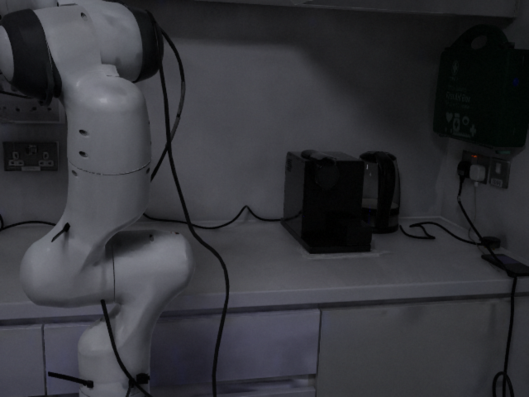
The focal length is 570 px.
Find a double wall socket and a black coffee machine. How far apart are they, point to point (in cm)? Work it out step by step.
Double wall socket: pixel (15, 156), depth ≈ 163.9 cm
Black coffee machine: pixel (321, 221), depth ≈ 159.4 cm
Offset in the image plane ≈ 89.1 cm
Depth offset = 163.9 - 159.4 = 4.5 cm
Total distance = √(offset in the image plane² + depth offset²) = √(89.1² + 4.5²) = 89.2 cm
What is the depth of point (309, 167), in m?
1.550
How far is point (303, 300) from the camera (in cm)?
129.5
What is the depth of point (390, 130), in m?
1.866
